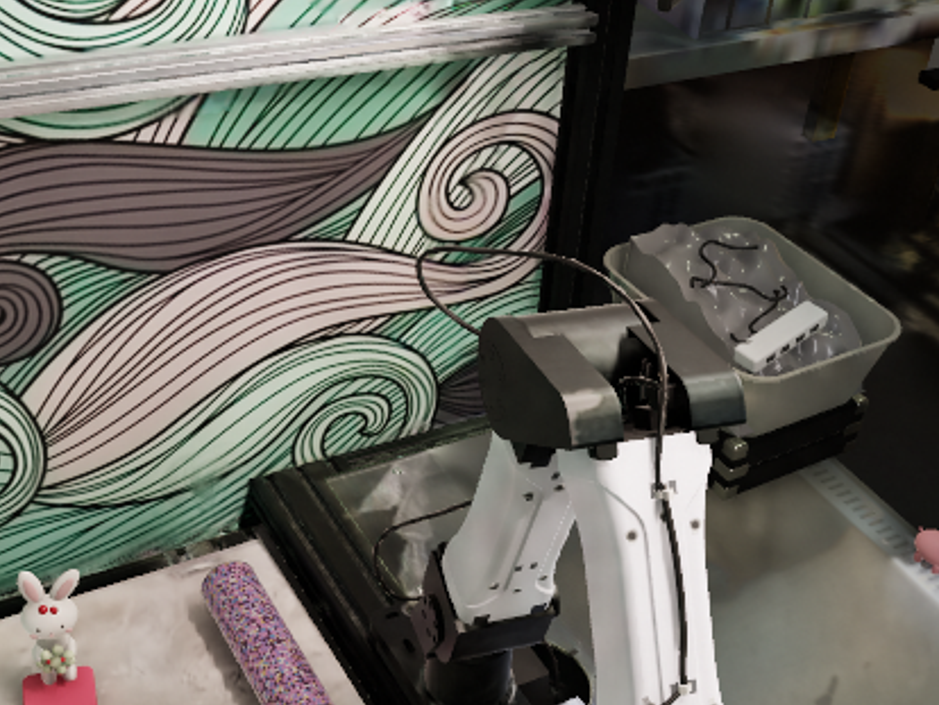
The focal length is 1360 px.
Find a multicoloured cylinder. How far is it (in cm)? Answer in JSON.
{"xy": [227, 601], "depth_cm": 102.9}
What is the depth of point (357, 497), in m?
1.193
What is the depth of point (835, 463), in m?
1.291
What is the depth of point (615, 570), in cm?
63.4
